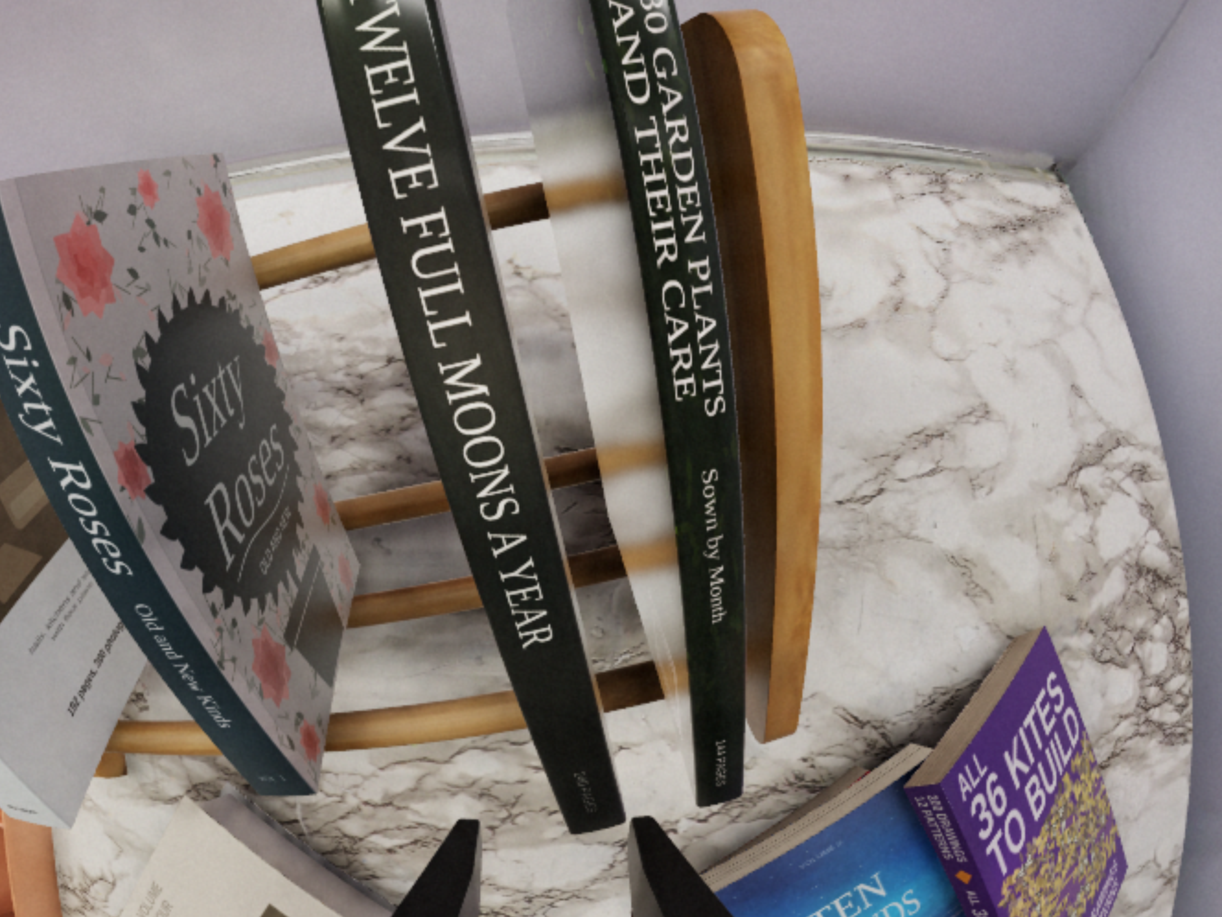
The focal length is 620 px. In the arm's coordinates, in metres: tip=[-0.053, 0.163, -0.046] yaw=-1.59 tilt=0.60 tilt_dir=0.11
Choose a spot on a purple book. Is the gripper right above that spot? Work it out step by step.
Purple book: pixel (1037, 857)
Spot straight below the gripper: (562, 792)
Error right in the picture ~ 0.222 m
Error up in the picture ~ -0.098 m
Picture right, in the arm's axes = (cos(yaw), sin(yaw)) = (cos(-1.59), sin(-1.59)) = (-0.019, -1.000)
Picture up, in the arm's axes = (-sin(yaw), cos(yaw)) = (1.000, -0.019)
Move = error right * picture right + error up * picture up = 0.222 * (-0.019, -1.000) + (-0.098) * (1.000, -0.019) = (-0.102, -0.220) m
Target = tip + move = (-0.053, 0.163) + (-0.102, -0.220) = (-0.155, -0.057) m
Distance to move = sqrt((-0.102)**2 + (-0.220)**2) = 0.242 m
Lined up (within 0.02 m)? 0.242 >= 0.02, so no
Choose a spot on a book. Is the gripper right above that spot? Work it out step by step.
Book: pixel (251, 626)
Spot straight below the gripper: (562, 792)
Error right in the picture ~ -0.093 m
Error up in the picture ~ 0.038 m
Picture right, in the arm's axes = (cos(yaw), sin(yaw)) = (cos(-1.59), sin(-1.59)) = (-0.019, -1.000)
Picture up, in the arm's axes = (-sin(yaw), cos(yaw)) = (1.000, -0.019)
Move = error right * picture right + error up * picture up = -0.093 * (-0.019, -1.000) + 0.038 * (1.000, -0.019) = (0.040, 0.092) m
Target = tip + move = (-0.053, 0.163) + (0.040, 0.092) = (-0.013, 0.255) m
Distance to move = sqrt(0.040**2 + 0.092**2) = 0.100 m
Lined up (within 0.02 m)? 0.100 >= 0.02, so no
